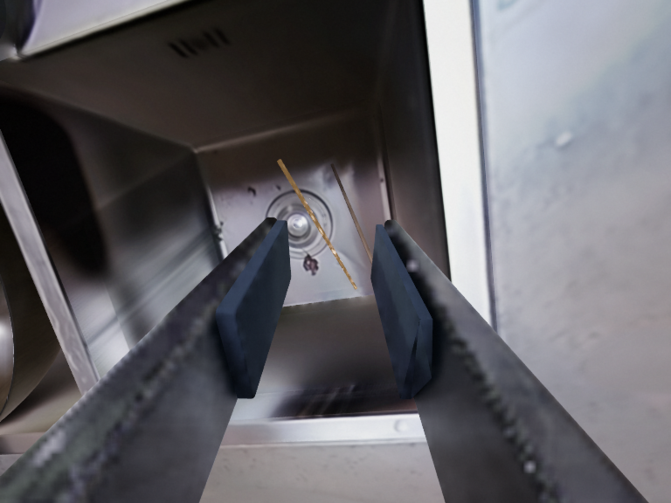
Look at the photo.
**Question:** How far does the camera sit from the strainer at pixel (299,233)? A rough figure will do.
**Answer:** 0.37 m.

**Question:** Which has the lower depth value, the spot at pixel (448,230) or the spot at pixel (428,214)?
**Answer:** the spot at pixel (448,230)

**Question:** Estimate the camera's range to the spot at pixel (151,217). A rough figure will do.
**Answer:** It's 0.28 m away.

